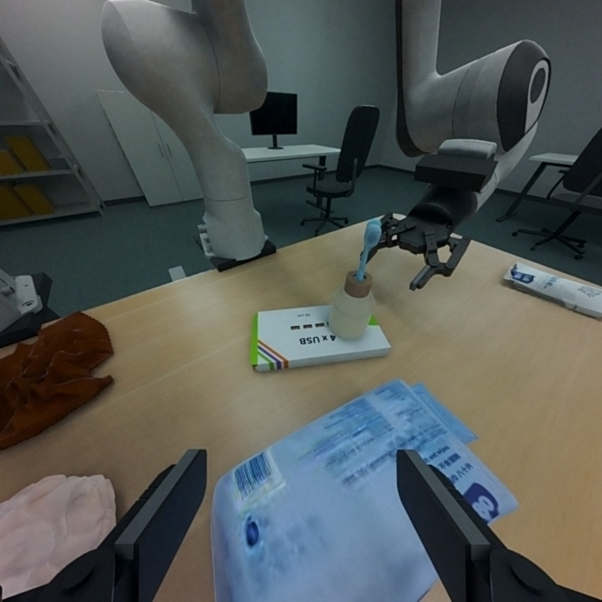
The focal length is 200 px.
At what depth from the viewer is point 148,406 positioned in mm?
273

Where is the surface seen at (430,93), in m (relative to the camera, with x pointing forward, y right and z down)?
(0.299, 0.196, -0.314)

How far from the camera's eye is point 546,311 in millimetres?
423

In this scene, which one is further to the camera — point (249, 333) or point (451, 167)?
point (249, 333)

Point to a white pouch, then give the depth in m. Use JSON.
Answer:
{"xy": [530, 282], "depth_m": 0.454}

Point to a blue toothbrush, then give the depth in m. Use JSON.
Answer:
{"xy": [371, 241], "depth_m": 0.217}

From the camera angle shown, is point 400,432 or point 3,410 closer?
point 400,432

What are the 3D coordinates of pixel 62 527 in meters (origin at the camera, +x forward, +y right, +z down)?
(0.152, -0.184, 0.174)

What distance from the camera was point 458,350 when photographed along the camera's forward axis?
1.143 feet

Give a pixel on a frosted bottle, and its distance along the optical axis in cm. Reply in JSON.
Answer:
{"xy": [357, 318], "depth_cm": 29.0}

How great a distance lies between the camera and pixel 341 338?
328 mm

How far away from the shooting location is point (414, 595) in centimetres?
11.5

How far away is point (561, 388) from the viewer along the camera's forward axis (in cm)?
30.3

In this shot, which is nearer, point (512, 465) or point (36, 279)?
point (512, 465)

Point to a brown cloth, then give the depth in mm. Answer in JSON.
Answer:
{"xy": [48, 398], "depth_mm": 252}

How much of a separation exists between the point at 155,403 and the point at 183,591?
0.182 metres

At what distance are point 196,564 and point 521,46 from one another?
0.641 m

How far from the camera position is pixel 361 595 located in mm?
113

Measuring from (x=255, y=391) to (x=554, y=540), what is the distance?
1.127 feet

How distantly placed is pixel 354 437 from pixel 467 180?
1.110 ft

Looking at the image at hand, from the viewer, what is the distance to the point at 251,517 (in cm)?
13.4
